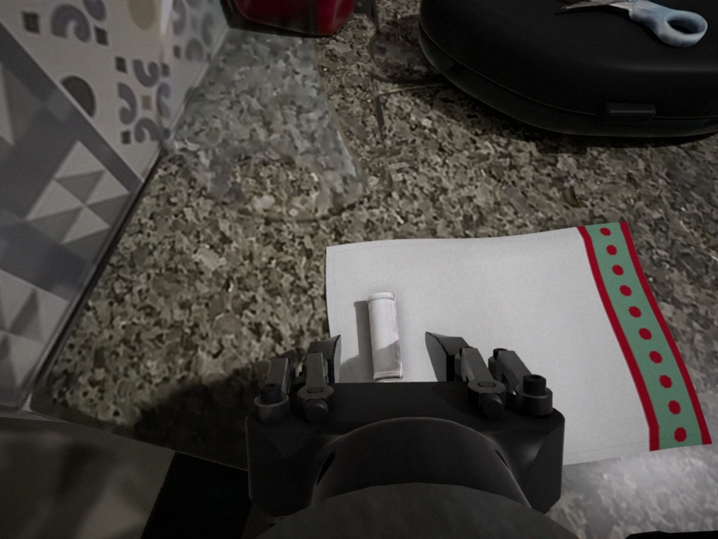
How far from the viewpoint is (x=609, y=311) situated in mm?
274

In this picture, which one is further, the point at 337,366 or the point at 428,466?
the point at 337,366

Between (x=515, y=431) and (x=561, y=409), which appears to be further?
(x=561, y=409)

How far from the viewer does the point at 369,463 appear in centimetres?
8.2

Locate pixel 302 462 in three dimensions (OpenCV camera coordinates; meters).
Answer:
(-0.014, 0.049, 0.106)

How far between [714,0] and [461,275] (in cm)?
26.5

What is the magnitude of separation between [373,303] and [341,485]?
0.18 m

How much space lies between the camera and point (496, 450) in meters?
0.10

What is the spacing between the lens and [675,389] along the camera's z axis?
254 mm

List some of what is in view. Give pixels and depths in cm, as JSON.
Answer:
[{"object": "light blue scissors", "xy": [650, 18], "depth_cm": 27.8}]

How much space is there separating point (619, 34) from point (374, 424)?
318mm

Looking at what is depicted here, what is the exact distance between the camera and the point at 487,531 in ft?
0.14

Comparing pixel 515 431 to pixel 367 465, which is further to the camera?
pixel 515 431

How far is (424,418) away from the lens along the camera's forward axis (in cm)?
9.5

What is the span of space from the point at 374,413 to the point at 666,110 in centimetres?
31.0

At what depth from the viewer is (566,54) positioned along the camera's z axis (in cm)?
27.6

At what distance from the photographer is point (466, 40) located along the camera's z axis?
30.5 cm

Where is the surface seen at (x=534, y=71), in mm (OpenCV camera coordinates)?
(122, -137, 288)
